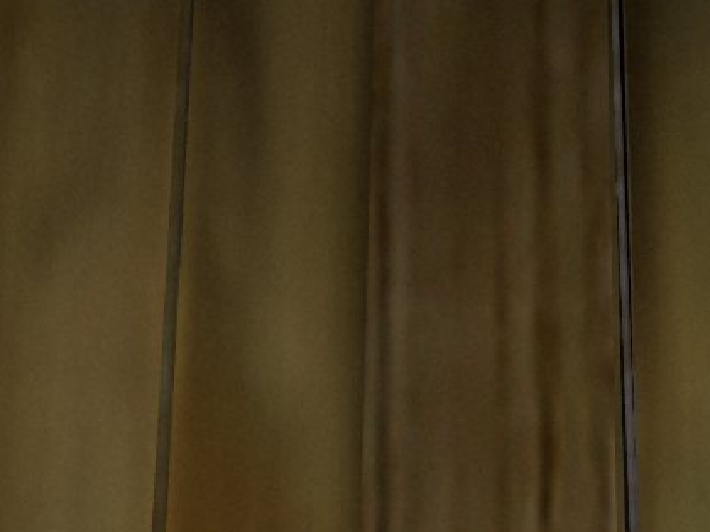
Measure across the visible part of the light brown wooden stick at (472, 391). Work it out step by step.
True size ≈ 3.1 cm
Edges: (365, 391), (613, 391)
Apparent size = 613 - 365 = 248 px
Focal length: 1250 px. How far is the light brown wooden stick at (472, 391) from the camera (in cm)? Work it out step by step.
Depth = focal length * true size / apparent size = 1250 * 3.1 / 248 = 15.6 cm
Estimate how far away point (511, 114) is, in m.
0.17
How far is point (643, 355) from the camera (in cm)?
17.7
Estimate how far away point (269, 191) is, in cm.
18.3
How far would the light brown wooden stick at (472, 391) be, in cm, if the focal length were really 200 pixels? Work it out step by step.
Depth = focal length * true size / apparent size = 200 * 3.1 / 248 = 2.5 cm
